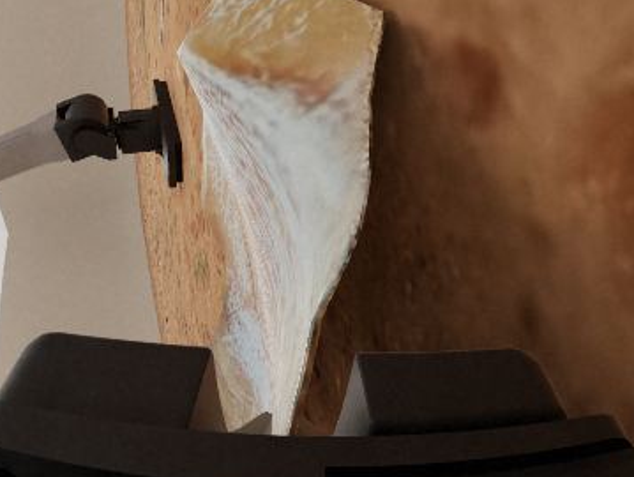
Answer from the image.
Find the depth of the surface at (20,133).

59.7 cm

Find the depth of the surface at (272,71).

13.8 cm

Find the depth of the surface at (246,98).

14.0 cm

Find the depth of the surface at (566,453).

3.7 cm

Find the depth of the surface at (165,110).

66.3 cm

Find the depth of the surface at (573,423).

3.9 cm

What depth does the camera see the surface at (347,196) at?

9.6 cm

